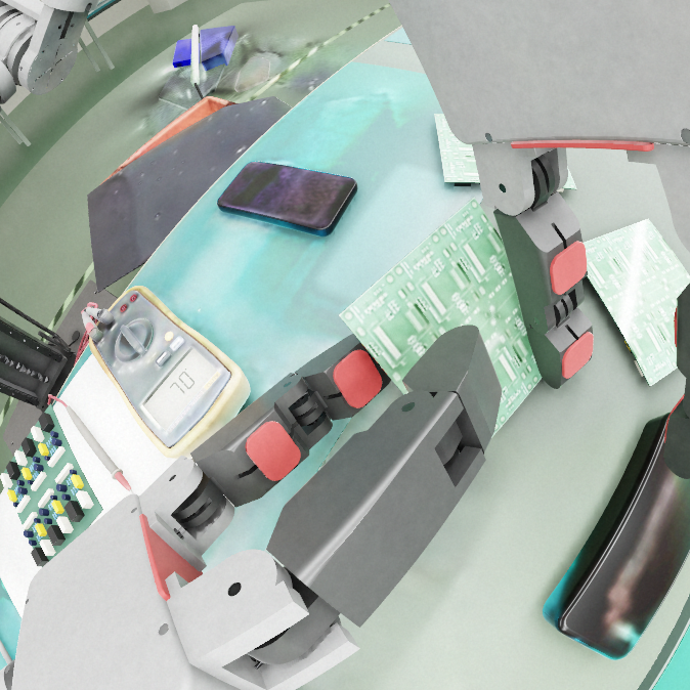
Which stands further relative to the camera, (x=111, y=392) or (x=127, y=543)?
(x=111, y=392)

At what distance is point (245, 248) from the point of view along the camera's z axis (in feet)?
1.217

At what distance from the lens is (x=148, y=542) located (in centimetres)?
14.3

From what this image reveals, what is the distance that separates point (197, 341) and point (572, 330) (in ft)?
0.931

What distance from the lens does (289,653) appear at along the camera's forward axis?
9.4cm

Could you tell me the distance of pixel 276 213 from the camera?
36.6cm

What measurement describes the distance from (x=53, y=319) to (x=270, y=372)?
1675 millimetres

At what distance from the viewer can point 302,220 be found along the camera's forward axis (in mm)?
356

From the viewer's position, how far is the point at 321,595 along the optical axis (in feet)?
0.327

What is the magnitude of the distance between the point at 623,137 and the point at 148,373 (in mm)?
332

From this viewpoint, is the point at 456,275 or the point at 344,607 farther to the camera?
the point at 456,275

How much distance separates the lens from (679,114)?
0.070 metres

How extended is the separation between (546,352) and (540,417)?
5.5cm

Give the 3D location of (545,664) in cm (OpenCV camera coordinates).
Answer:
(15.1, 24.7, 18.8)

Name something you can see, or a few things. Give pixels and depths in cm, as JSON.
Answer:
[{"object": "black slab", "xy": [252, 196], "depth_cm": 38.2}, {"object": "green circuit board", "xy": [36, 491], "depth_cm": 29.6}, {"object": "red-tipped probe", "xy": [111, 469], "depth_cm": 28.5}]

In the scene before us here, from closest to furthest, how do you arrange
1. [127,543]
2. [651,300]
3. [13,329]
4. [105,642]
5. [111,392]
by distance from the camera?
1. [105,642]
2. [127,543]
3. [651,300]
4. [111,392]
5. [13,329]

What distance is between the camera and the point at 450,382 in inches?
5.99

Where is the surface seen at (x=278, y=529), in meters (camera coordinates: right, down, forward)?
(-0.023, 0.065, 0.121)
